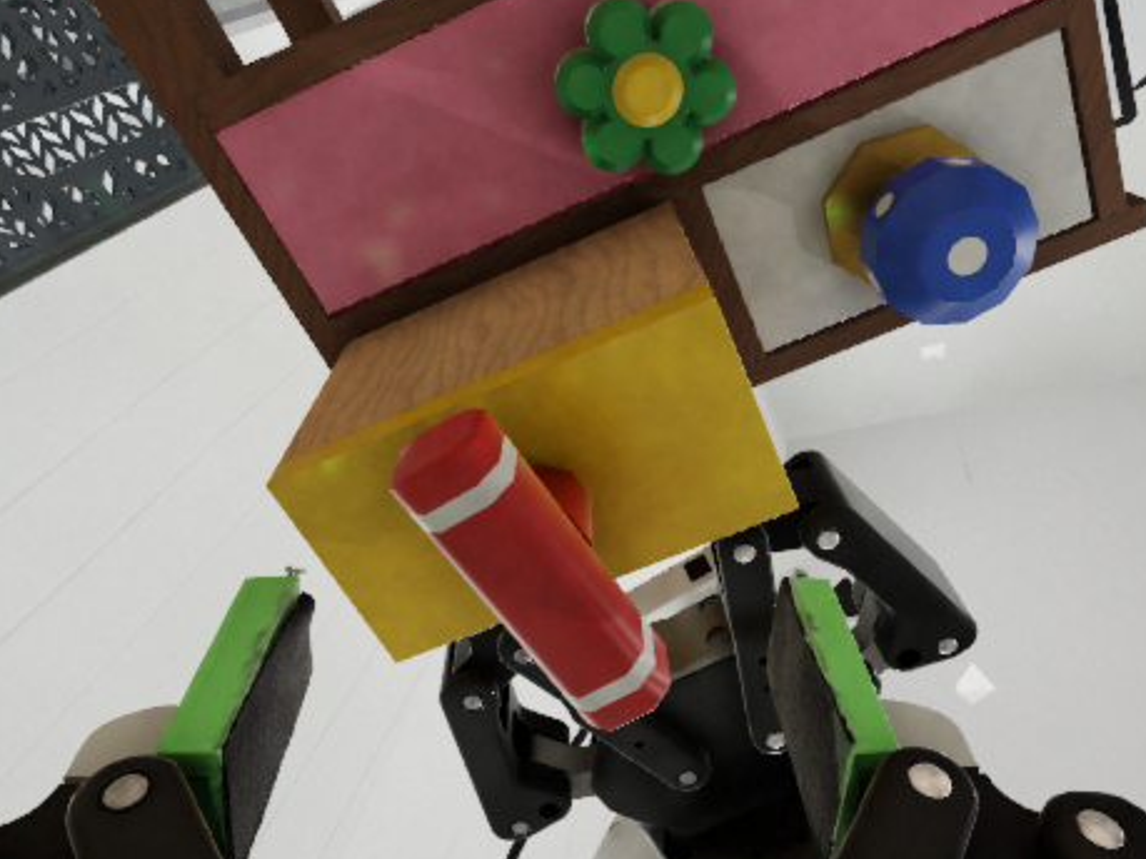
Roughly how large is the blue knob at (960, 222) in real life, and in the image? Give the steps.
Actual size ~ 3.7 cm
Endpoints: (901, 311), (996, 169)
Size in pixels = sqrt((996 - 901)**2 + (311 - 169)**2) = 171 px
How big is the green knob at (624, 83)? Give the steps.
Actual size ~ 3.9 cm
Endpoints: (554, 80), (736, 89)
Size in pixels = sqrt((736 - 554)**2 + (89 - 80)**2) = 182 px
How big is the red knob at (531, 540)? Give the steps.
Actual size ~ 6.5 cm
Endpoints: (432, 424), (663, 696)
Size in pixels = sqrt((663 - 432)**2 + (696 - 424)**2) = 357 px
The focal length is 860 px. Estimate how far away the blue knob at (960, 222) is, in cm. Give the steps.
Distance = focal length * actual size / size in pixels = 860 * 3.7 / 171 = 18.6 cm
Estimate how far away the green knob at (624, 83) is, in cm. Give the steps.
Distance = focal length * actual size / size in pixels = 860 * 3.9 / 182 = 18.4 cm
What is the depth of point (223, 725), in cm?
10.9
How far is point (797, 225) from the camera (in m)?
0.230
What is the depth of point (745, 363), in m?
0.247
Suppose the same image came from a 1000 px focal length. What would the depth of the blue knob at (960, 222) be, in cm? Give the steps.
Distance = focal length * actual size / size in pixels = 1000 * 3.7 / 171 = 21.6 cm
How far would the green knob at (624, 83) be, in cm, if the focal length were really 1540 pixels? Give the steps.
Distance = focal length * actual size / size in pixels = 1540 * 3.9 / 182 = 33.0 cm
